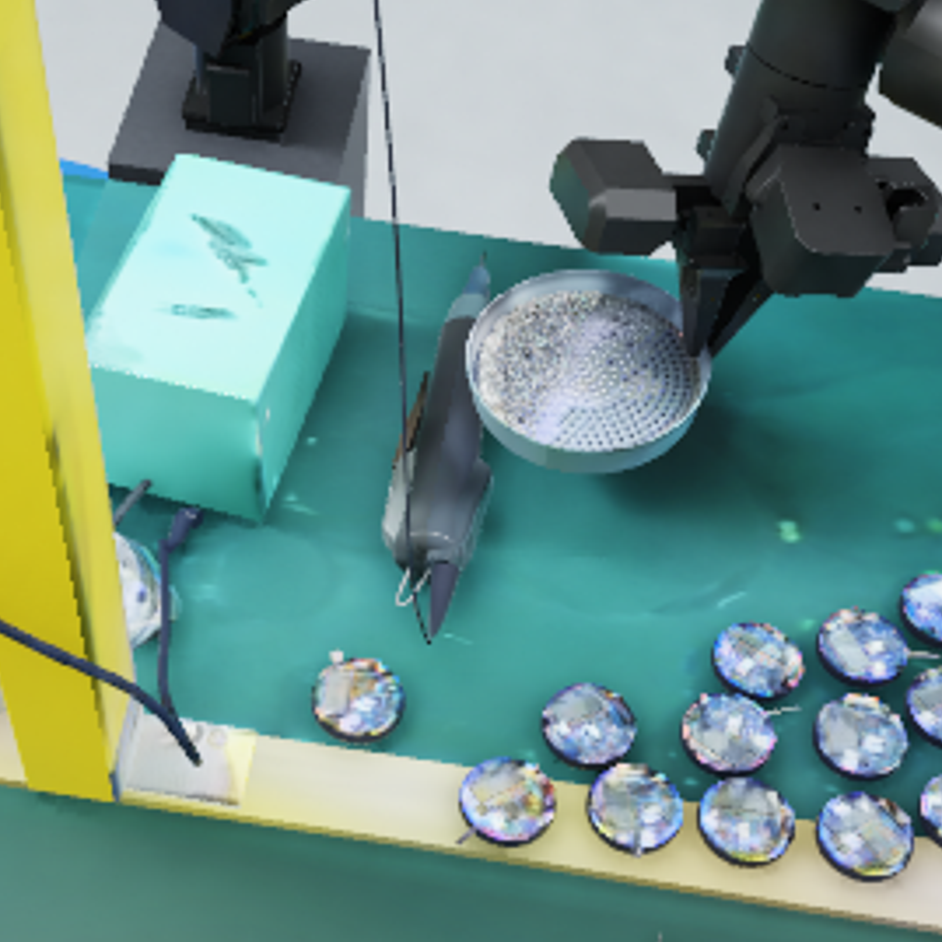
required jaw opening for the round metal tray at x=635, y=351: 4.7 inches
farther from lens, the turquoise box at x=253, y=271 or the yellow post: the turquoise box
